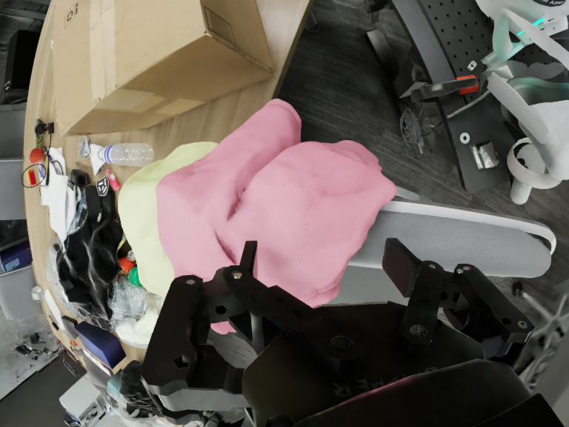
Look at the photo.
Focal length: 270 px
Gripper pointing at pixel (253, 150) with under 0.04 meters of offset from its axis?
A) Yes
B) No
B) No
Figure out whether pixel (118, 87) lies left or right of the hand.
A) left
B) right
A) left
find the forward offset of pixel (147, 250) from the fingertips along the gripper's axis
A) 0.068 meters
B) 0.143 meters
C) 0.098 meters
A) 0.068 meters
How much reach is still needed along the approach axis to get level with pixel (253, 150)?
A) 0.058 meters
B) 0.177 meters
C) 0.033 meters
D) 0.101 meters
A) 0.058 meters
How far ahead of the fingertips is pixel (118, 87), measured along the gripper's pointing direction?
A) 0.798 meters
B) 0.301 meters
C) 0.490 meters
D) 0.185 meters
D) 0.185 meters
